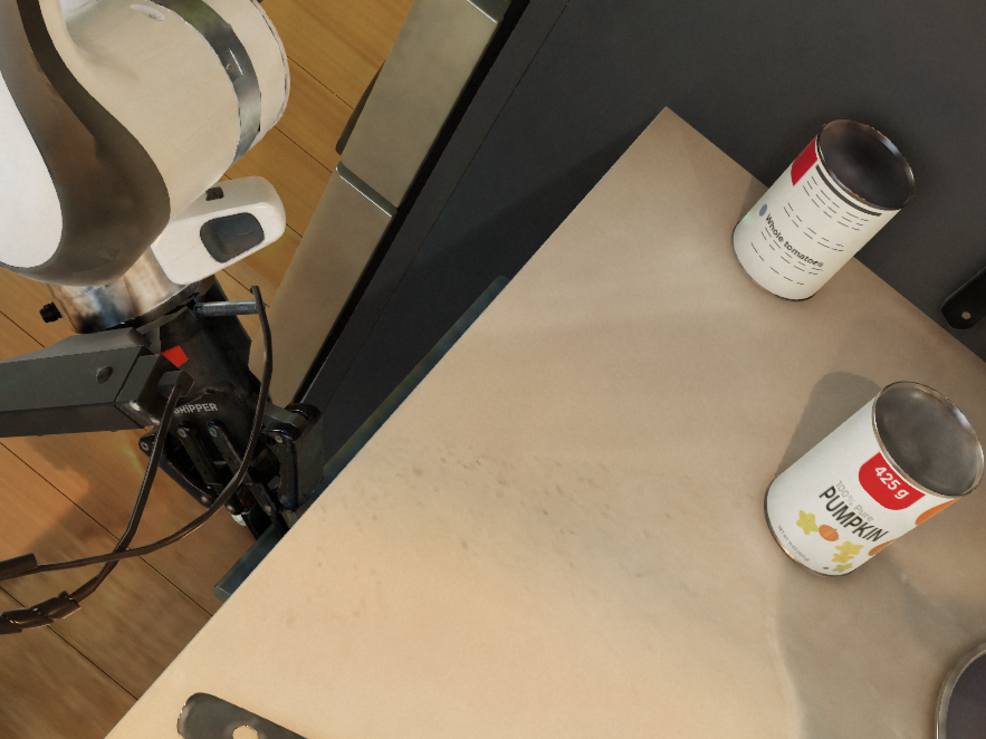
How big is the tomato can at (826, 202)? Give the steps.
Actual size ≈ 13.1 cm
Opposite edges: (749, 281), (889, 140)
Apparent size = √((889 − 749)² + (281 − 140)²) = 199 px
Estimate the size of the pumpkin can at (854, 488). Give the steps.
Actual size ≈ 13.3 cm
Opposite edges: (775, 541), (964, 415)
Apparent size = √((964 − 775)² + (541 − 415)²) = 227 px
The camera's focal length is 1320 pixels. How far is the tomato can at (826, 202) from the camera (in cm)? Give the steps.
Distance = focal length × actual size / apparent size = 1320 × 13.1 / 199 = 86.9 cm
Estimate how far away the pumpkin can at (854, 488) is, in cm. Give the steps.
Distance = focal length × actual size / apparent size = 1320 × 13.3 / 227 = 77.3 cm
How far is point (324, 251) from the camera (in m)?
1.32
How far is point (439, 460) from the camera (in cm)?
75.1
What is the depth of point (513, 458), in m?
0.77
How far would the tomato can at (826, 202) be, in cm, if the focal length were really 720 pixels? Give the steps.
Distance = focal length × actual size / apparent size = 720 × 13.1 / 199 = 47.4 cm
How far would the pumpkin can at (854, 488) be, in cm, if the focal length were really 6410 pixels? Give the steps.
Distance = focal length × actual size / apparent size = 6410 × 13.3 / 227 = 375.6 cm
